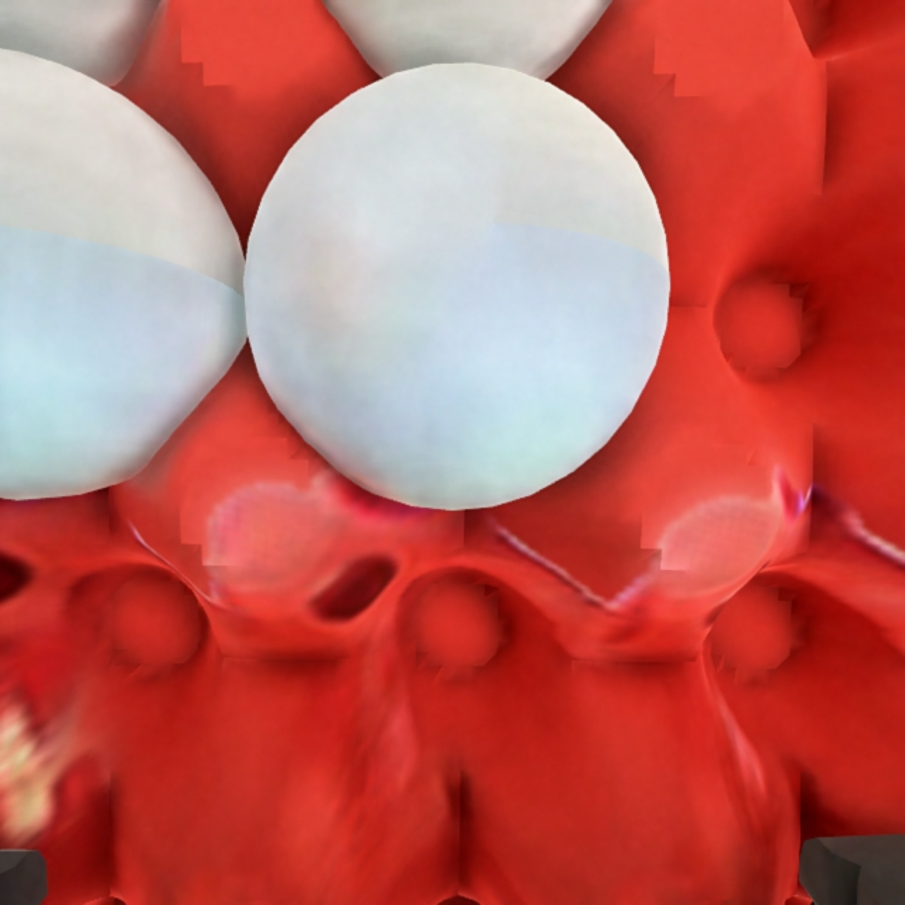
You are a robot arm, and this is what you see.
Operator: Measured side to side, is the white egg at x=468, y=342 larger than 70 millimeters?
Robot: No
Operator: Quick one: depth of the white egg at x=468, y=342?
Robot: 65 millimeters
